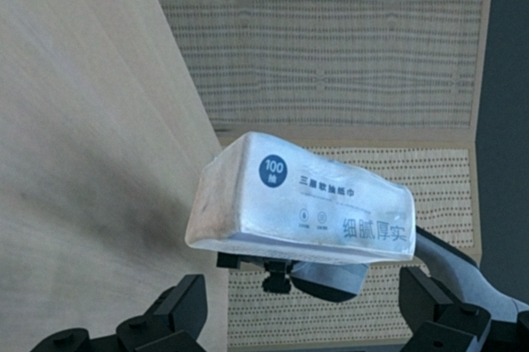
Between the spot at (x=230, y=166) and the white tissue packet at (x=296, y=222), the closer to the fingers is the white tissue packet at (x=296, y=222).
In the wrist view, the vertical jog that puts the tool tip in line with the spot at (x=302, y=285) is 145 mm down.
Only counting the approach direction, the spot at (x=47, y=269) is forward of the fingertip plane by 103 mm.
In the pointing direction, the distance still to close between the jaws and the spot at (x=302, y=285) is 317 mm.
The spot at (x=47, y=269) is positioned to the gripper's left.
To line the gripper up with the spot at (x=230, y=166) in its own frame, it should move 43 mm left and 49 mm up.
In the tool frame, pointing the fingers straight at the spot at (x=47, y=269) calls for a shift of 195 mm left and 32 mm down.
